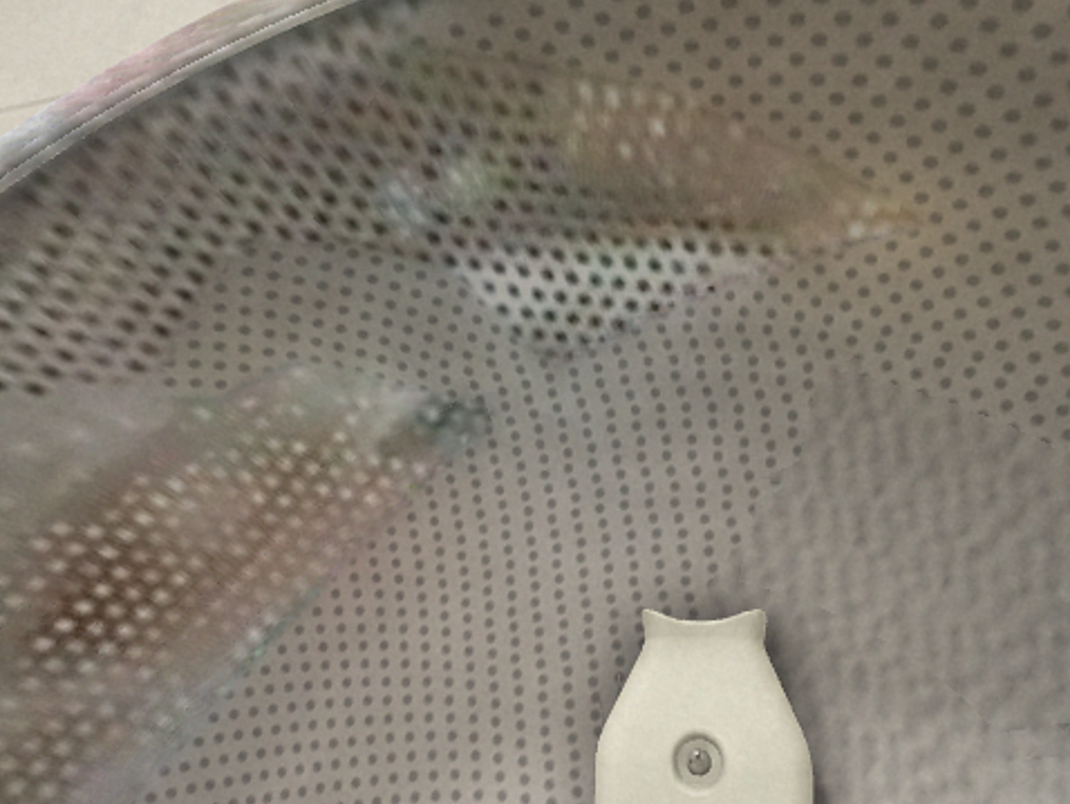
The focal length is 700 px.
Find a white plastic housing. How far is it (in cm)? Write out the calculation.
Pixel: (699, 724)
Opposite edges: (597, 752), (812, 775)
Size in the image = sqrt((812 - 597)^2 + (775 - 752)^2) = 216 px
Physical size: about 3.4 cm
Distance = focal length * physical size / size in the image = 700 * 3.4 / 216 = 11.0 cm
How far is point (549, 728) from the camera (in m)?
0.132
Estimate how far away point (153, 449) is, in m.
0.133
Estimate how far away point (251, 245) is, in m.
0.118
